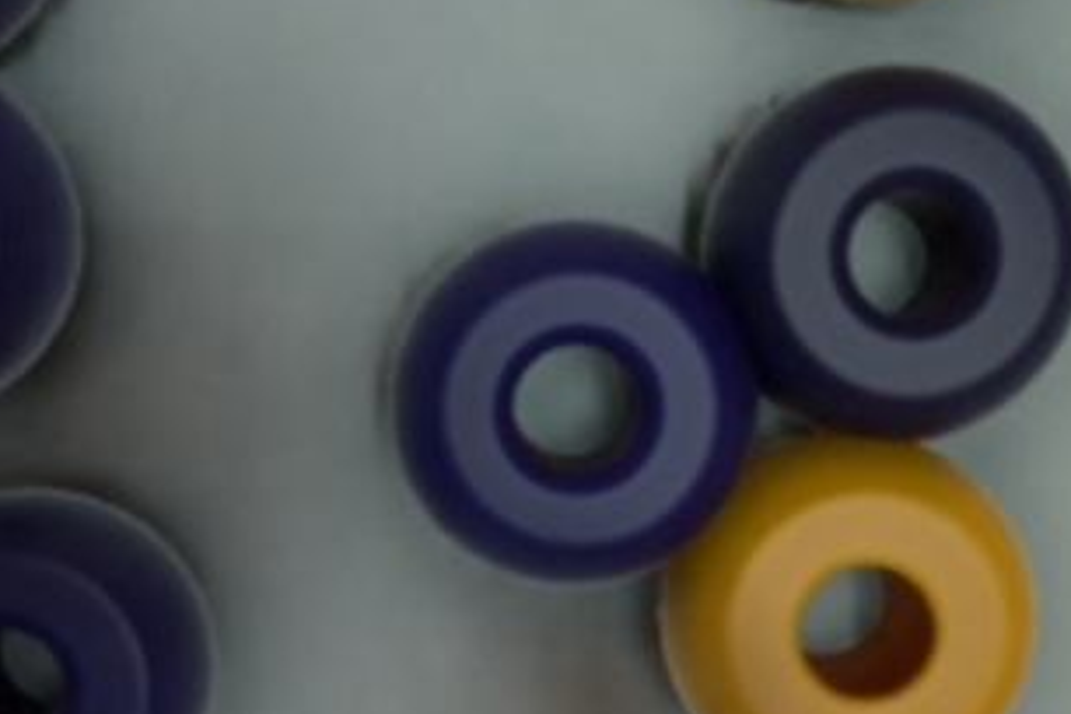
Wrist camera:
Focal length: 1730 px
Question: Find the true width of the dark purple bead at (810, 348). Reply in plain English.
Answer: The dark purple bead at (810, 348) is approximately 2.8 cm in width.

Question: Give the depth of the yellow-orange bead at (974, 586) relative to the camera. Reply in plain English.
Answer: The yellow-orange bead at (974, 586) appears at a camera distance of 13.6 cm.

